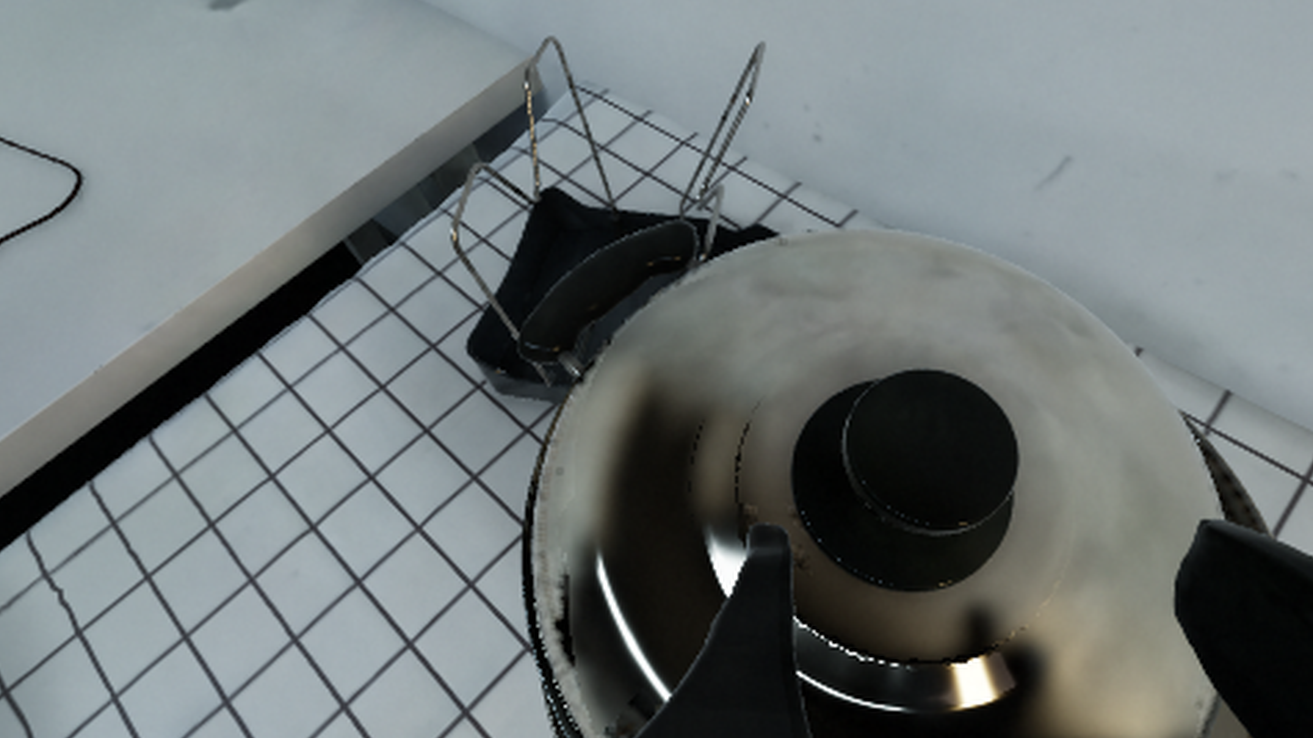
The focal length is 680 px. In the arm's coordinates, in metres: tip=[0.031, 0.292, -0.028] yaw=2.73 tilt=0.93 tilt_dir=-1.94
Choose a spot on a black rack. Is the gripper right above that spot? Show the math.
Black rack: pixel (576, 225)
Where the gripper would land: (929, 627)
Gap right in the picture ≈ -0.159 m
Gap up in the picture ≈ 0.308 m
Picture right, in the arm's axes = (cos(yaw), sin(yaw)) = (cos(2.73), sin(2.73)) = (-0.916, 0.400)
Picture up, in the arm's axes = (-sin(yaw), cos(yaw)) = (-0.400, -0.916)
Move = gap right × picture right + gap up × picture up = -0.159 × (-0.916, 0.400) + 0.308 × (-0.400, -0.916) = (0.022, -0.346) m
Goal = tip + move = (0.031, 0.292) + (0.022, -0.346) = (0.053, -0.054) m
Distance to move = √(0.022² + (-0.346)²) = 0.347 m
Lined up (within 0.02 m)? 0.347 ≥ 0.02, so no
